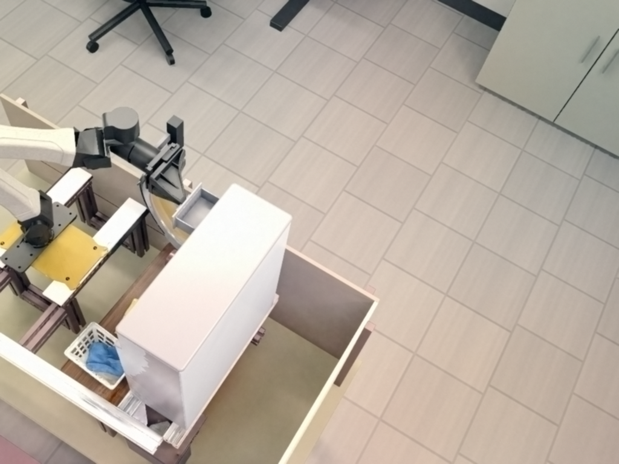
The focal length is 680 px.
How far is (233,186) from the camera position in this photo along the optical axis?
135.3cm

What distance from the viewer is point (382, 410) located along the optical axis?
254.7 cm

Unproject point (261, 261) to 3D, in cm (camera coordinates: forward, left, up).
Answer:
(128.1, 9.1, -5.5)

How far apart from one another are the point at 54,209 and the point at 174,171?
465 millimetres

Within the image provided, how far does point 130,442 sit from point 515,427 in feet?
5.223

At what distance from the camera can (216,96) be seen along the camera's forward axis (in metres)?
3.176

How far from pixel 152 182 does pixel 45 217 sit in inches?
12.92

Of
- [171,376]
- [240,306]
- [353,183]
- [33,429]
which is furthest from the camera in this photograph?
[353,183]

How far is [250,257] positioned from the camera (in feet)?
4.199

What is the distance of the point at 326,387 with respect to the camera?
1.378 meters

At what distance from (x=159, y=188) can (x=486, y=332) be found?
1.799 m

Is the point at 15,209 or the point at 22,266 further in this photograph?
the point at 22,266

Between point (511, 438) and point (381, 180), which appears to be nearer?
point (511, 438)

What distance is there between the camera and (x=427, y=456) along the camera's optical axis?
2.485 metres

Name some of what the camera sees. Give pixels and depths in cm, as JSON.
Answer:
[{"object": "washing machine", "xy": [232, 254], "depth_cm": 127.8}, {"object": "white plastic basket", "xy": [107, 376], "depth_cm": 160.9}]

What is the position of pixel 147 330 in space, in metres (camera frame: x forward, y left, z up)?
(1.183, 0.283, -0.173)

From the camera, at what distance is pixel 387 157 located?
313.6 cm

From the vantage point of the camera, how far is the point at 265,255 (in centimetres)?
128.7
